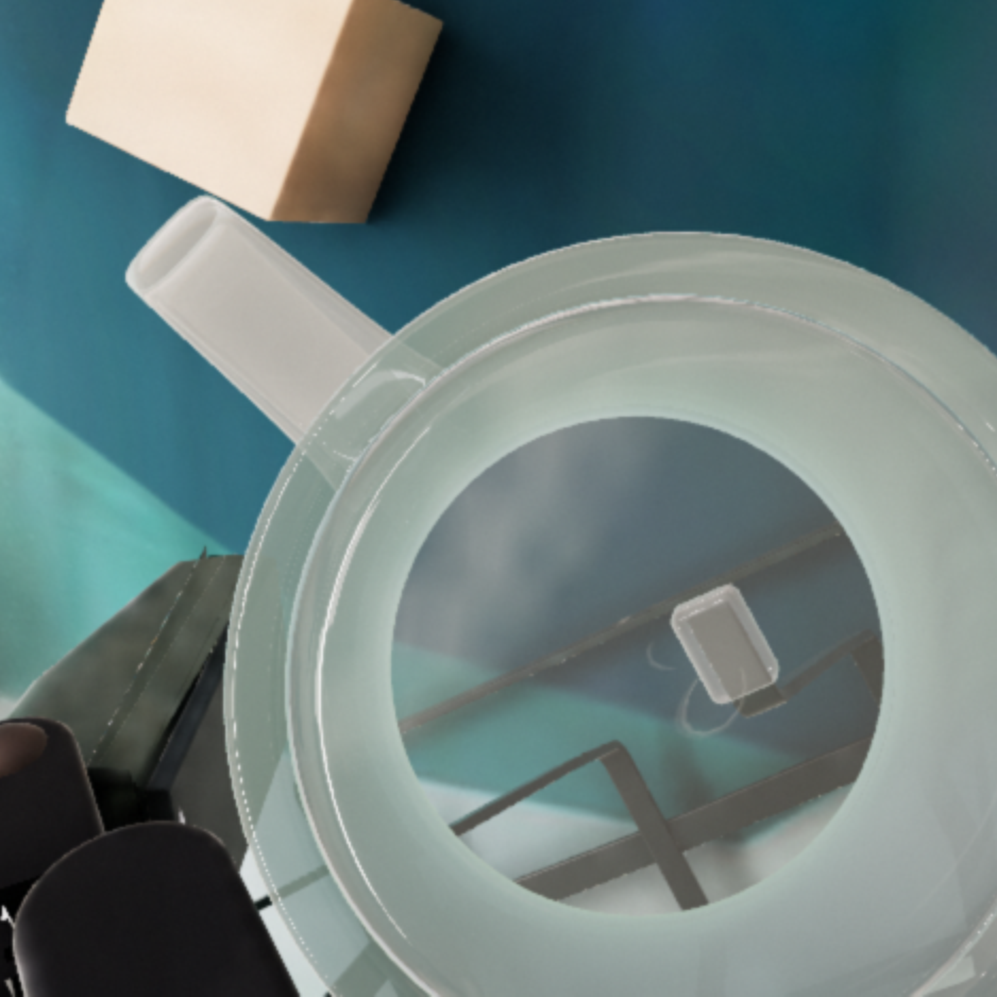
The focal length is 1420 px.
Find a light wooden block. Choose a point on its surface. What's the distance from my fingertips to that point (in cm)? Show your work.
Where the fingertips would meet: at (669, 573), depth ≈ 14.5 cm
Light wooden block: at (241, 77), depth ≈ 33.8 cm
Forward = object depth − fingertip depth = 33.8 − 14.5 = 19.3 cm
Right of the fingertips ≈ -9.6 cm
Down from the fingertips ≈ -10.7 cm
Distance = √(forward² + right² + down²) = √(19.3² + (-9.6)² + (-10.7)²) = 24.1 cm
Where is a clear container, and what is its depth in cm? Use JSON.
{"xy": [651, 589], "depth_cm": 11.1}
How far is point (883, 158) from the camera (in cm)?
37.0
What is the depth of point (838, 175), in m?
0.37
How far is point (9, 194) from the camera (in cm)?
42.4
